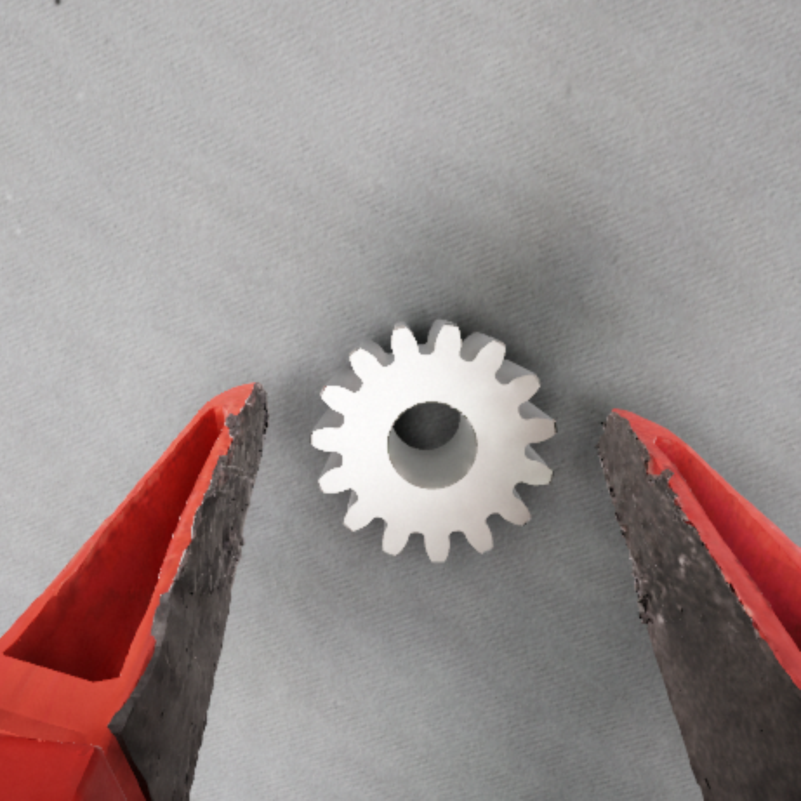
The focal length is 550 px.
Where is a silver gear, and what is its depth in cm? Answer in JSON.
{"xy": [426, 482], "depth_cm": 9.8}
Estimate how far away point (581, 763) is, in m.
0.124
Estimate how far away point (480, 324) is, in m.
0.117
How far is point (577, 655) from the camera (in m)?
0.122
